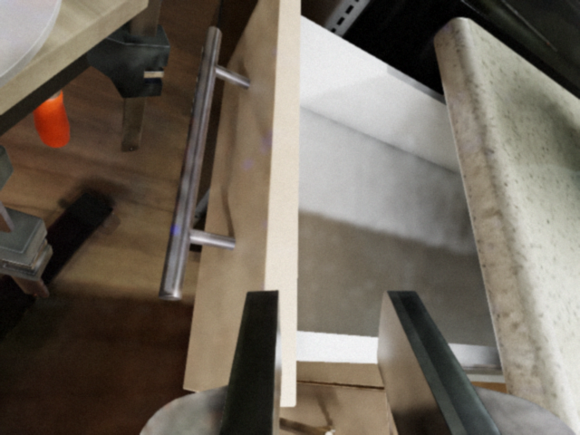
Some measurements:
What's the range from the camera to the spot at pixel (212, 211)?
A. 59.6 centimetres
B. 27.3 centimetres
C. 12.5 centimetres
B
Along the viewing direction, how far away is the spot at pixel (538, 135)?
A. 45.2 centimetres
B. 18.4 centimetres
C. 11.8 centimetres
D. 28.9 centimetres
D
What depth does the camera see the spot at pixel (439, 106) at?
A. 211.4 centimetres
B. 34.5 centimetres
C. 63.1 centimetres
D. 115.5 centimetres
B
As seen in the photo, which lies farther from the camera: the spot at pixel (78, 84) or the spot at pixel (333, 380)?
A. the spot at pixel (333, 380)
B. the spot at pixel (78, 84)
B
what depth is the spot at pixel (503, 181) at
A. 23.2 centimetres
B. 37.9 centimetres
A
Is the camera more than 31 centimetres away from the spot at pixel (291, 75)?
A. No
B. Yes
A
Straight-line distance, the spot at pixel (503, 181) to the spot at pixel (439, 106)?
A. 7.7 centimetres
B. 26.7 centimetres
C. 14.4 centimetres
C
